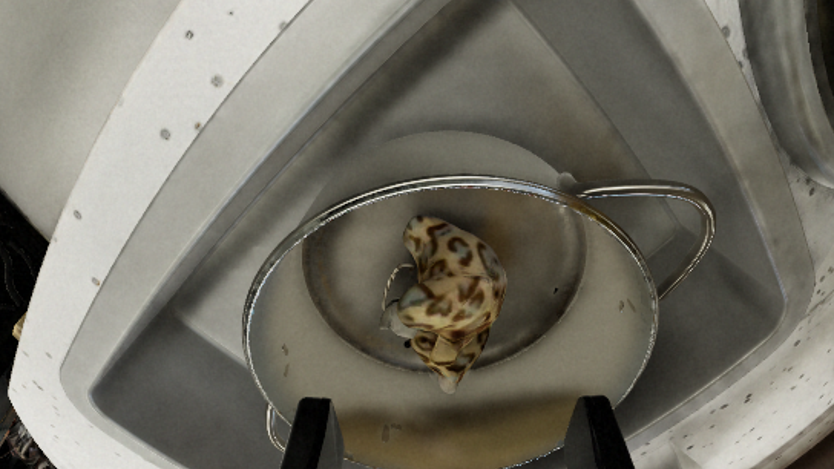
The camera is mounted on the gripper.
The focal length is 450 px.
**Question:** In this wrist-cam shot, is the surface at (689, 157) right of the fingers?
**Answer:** Yes.

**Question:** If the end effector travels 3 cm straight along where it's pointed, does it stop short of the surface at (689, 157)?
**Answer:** Yes.

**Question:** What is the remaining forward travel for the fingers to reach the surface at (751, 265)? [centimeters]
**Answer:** 4.1

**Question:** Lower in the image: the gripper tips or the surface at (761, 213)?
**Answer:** The gripper tips.

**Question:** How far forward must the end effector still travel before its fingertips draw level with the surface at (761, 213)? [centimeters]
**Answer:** 2.4

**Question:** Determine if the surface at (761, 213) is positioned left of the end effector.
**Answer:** No.

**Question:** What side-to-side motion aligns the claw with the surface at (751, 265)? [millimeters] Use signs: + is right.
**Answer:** 106

